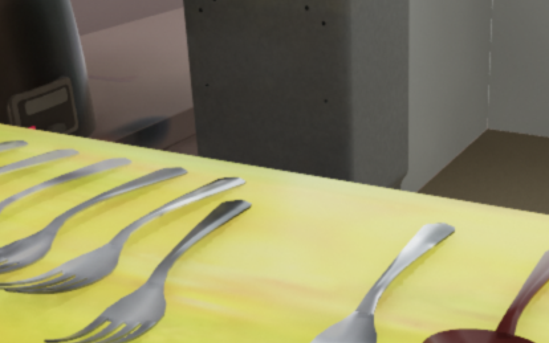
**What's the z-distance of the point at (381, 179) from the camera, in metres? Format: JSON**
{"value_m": 1.006}

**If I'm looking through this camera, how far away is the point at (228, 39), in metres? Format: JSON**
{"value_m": 0.957}

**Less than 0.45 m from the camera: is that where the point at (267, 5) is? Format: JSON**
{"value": false}

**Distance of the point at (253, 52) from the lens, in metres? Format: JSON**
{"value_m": 0.947}

